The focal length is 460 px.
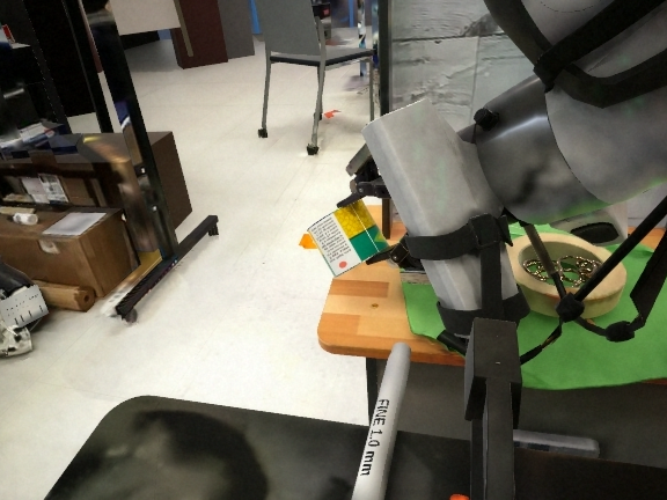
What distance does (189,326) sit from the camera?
136.0 cm

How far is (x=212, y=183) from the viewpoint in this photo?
2.303 meters

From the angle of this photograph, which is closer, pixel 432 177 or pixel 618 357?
pixel 432 177

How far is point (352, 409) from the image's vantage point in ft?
3.520

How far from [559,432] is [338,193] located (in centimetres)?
169.3

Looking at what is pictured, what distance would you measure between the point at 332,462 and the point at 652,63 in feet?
0.668

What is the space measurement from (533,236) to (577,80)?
0.135m

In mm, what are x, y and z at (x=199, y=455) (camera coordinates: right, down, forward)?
(-59, 91, 199)

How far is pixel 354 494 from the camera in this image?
0.560 ft

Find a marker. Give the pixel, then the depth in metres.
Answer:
(385, 416), 0.197 metres

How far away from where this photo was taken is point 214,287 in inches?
60.04

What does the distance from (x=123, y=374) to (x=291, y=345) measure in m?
0.459

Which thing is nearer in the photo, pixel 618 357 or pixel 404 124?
pixel 404 124

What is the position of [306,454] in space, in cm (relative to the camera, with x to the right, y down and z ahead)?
(-1.2, 8.8, 19.7)

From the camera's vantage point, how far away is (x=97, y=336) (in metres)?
1.349

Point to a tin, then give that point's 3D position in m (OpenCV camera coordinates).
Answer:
(341,237), at (0.007, -0.011, 0.430)

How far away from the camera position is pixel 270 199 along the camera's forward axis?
2.088 m

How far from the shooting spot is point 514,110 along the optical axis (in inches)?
10.18

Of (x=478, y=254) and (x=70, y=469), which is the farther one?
(x=478, y=254)
